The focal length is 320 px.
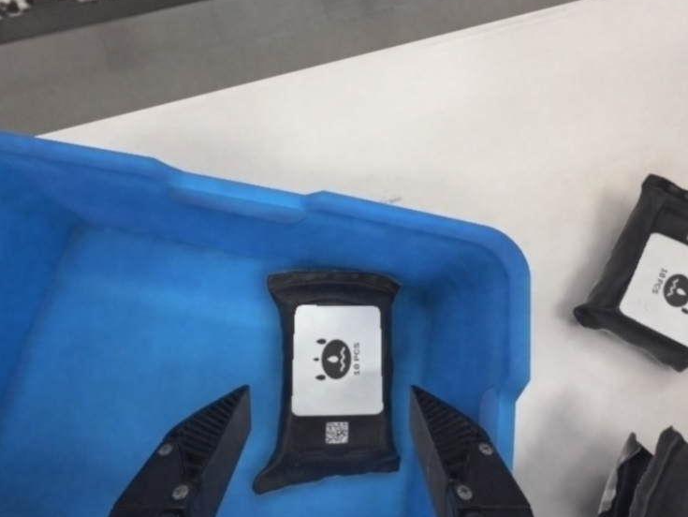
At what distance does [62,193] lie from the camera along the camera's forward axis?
0.643 ft

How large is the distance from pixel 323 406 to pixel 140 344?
0.438 ft

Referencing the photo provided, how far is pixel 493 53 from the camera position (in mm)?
293

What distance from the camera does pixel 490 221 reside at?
0.836ft

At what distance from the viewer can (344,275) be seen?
21.8 centimetres

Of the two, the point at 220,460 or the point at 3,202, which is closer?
the point at 220,460

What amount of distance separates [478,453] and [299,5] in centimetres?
156.0

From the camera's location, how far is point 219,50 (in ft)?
3.852

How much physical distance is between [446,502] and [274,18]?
5.014 feet

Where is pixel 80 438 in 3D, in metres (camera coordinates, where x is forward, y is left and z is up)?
(0.204, 0.168, -0.115)

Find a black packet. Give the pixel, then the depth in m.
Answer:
(341, 422), 0.191 m

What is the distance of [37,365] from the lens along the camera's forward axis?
213 millimetres

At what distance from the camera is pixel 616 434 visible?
223 millimetres

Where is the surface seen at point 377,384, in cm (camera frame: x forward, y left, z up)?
(19.5, -2.0, -7.7)

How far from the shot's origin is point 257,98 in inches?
10.64

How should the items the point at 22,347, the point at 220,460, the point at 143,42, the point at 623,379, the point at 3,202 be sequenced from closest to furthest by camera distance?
the point at 220,460, the point at 3,202, the point at 22,347, the point at 623,379, the point at 143,42

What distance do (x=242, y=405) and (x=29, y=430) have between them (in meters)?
0.162

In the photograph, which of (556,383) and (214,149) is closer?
(556,383)
